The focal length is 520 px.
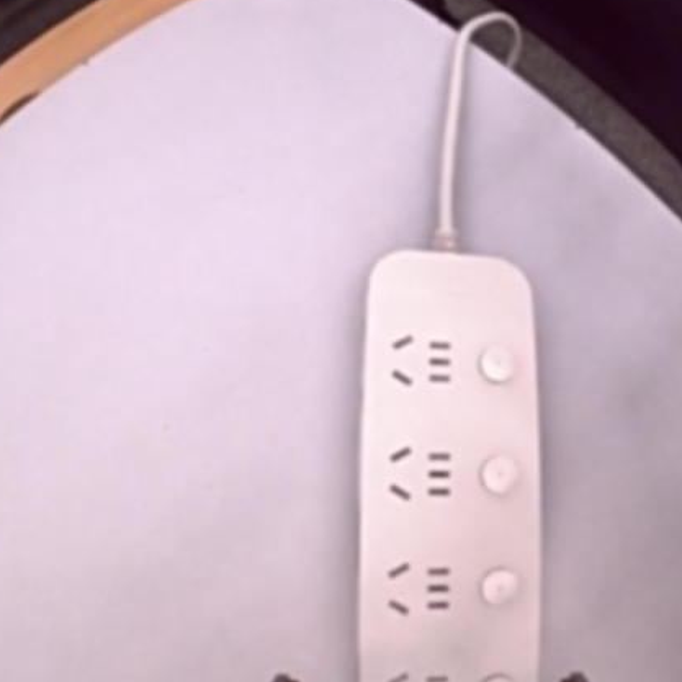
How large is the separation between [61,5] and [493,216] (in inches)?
64.91

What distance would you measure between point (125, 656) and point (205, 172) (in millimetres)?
231

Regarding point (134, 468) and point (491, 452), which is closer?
point (491, 452)

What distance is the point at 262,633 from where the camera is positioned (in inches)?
7.45

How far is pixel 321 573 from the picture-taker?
0.647 feet

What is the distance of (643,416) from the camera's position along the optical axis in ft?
0.707

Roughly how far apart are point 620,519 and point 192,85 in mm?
322

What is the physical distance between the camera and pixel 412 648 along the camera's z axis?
0.160m

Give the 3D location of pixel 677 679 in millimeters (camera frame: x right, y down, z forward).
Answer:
(156, 168, 175)

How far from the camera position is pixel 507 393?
188 mm

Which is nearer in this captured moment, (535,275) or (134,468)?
(134,468)

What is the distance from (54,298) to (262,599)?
0.557 feet

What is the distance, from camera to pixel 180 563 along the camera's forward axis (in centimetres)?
19.8

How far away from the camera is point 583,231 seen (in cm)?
24.4

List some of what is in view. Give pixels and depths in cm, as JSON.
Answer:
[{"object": "white power strip", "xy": [453, 455], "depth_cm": 18.1}, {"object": "white power cord", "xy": [458, 67], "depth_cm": 25.6}]

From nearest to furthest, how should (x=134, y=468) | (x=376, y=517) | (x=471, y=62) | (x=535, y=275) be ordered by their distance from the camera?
(x=376, y=517)
(x=134, y=468)
(x=535, y=275)
(x=471, y=62)

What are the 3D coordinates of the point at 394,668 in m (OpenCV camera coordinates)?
(0.015, 0.116, 0.158)

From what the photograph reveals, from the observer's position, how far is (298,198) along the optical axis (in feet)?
0.811
